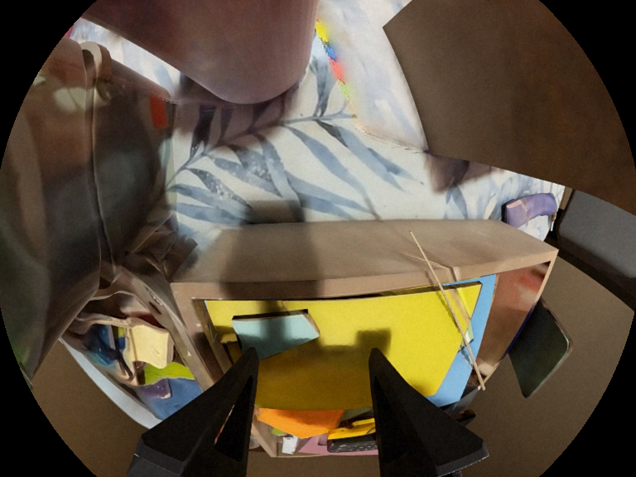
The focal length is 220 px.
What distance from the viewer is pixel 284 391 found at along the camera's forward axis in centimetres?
13.4

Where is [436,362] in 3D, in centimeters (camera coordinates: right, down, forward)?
(8.4, 8.8, 12.7)

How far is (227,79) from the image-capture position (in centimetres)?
7.7

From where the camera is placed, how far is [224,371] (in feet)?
0.404

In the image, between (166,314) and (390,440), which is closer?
(390,440)

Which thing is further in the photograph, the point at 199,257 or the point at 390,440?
the point at 199,257

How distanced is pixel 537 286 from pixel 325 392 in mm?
207

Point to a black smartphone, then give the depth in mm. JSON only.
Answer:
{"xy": [549, 339], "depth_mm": 104}

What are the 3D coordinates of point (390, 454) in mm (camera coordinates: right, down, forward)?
(34, 101, 66)

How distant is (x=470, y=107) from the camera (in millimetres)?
93

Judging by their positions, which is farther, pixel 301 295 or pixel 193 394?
pixel 193 394

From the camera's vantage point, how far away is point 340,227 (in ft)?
0.531

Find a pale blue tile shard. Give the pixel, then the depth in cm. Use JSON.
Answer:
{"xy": [297, 328], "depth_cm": 10.9}

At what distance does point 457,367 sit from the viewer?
0.529 ft

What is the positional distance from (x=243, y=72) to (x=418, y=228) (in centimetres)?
15.3

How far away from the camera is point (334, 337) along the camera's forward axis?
11.7cm

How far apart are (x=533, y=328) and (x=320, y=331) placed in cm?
21.0

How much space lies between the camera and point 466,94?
0.298 feet

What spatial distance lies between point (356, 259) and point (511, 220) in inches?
8.03
